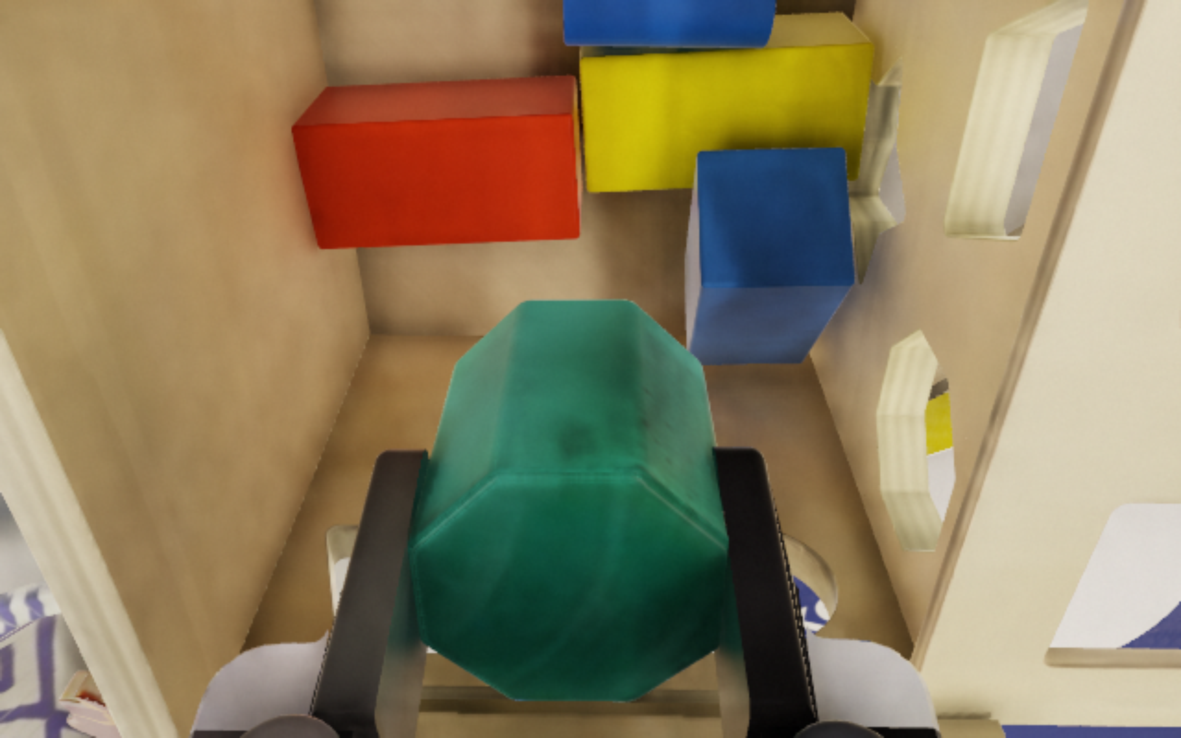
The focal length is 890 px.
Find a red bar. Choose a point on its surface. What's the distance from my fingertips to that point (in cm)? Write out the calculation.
Where the fingertips would meet: pixel (574, 495), depth ≈ 12.2 cm
Red bar: pixel (355, 150), depth ≈ 18.6 cm
Ahead = object depth − fingertip depth = 18.6 − 12.2 = 6.4 cm
Right of the fingertips ≈ -4.7 cm
Down from the fingertips ≈ -6.3 cm
Straight-line distance = √(ahead² + right² + down²) = √(6.4² + (-4.7)² + (-6.3)²) = 10.1 cm
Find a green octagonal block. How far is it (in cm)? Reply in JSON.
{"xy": [567, 571], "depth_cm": 10.3}
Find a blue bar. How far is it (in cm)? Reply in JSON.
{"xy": [794, 198], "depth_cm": 17.3}
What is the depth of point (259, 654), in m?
0.093
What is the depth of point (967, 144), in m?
0.139
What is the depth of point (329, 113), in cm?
19.0
